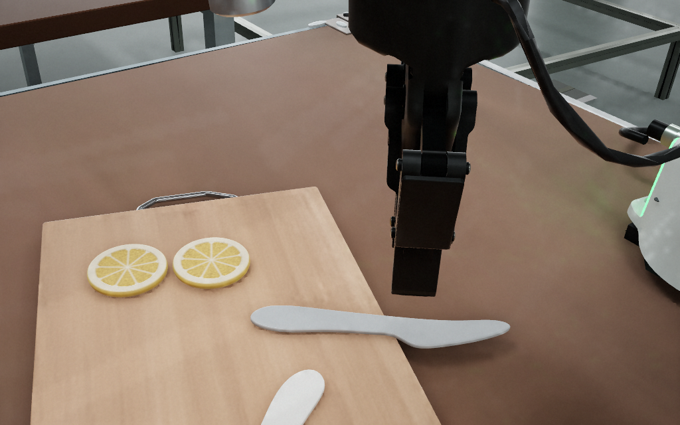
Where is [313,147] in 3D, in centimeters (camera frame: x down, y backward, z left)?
(-6.8, -74.3, 2.8)

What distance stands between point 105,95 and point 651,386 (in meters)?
0.649

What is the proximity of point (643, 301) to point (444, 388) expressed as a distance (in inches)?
7.63

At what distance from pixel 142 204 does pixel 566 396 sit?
0.395 m

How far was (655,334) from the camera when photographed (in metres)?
0.526

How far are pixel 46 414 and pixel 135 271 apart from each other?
13.2cm

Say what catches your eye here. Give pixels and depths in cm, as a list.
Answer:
- grey knife (462,331): 49.5 cm
- white knife (285,406): 43.4 cm

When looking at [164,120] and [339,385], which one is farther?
[164,120]

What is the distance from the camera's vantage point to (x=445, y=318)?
1.745ft

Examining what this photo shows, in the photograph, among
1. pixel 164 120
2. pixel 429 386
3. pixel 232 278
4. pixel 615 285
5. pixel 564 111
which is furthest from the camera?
pixel 164 120

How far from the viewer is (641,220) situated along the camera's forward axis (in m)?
0.603

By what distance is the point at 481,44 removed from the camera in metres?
0.272

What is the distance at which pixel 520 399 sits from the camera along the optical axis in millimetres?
469

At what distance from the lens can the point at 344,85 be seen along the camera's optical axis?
87.7cm

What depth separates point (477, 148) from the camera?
0.754m

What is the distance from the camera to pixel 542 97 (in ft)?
2.846

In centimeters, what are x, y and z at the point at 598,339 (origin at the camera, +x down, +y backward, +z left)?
(9.3, -51.9, -19.0)

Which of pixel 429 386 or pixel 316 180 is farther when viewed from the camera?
pixel 316 180
